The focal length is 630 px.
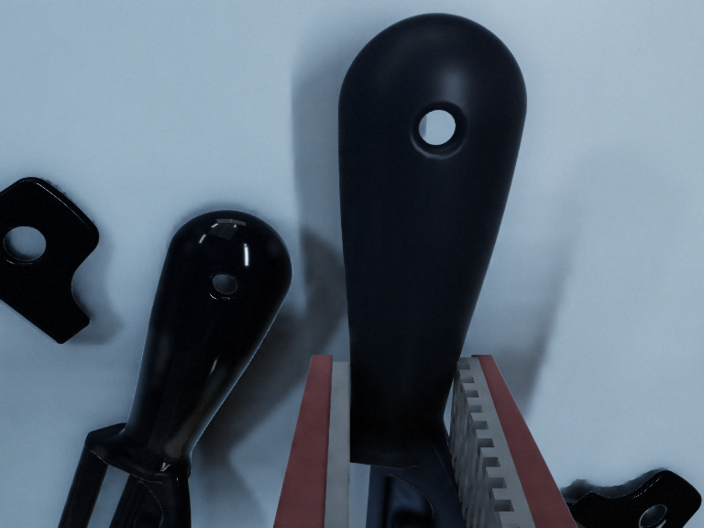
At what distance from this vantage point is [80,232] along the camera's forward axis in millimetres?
135

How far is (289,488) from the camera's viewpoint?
0.08 meters

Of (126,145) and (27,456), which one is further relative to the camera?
(27,456)

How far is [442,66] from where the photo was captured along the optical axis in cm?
8.1

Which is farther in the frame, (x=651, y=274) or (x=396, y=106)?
(x=651, y=274)

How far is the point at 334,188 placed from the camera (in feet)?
0.44

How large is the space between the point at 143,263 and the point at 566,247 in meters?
0.09

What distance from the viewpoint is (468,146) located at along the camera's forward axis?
8.5cm

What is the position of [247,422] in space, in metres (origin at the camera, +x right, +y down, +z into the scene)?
(-0.028, 0.042, 0.167)

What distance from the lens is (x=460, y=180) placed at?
3.45 inches

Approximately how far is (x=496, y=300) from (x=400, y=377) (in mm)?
48

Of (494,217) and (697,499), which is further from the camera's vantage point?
(697,499)

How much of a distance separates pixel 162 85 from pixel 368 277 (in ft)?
0.19

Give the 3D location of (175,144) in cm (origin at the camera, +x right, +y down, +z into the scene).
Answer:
(-3.6, -2.4, 12.8)

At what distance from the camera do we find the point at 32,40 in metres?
0.12

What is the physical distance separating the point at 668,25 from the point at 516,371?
8.4cm

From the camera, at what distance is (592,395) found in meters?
0.16
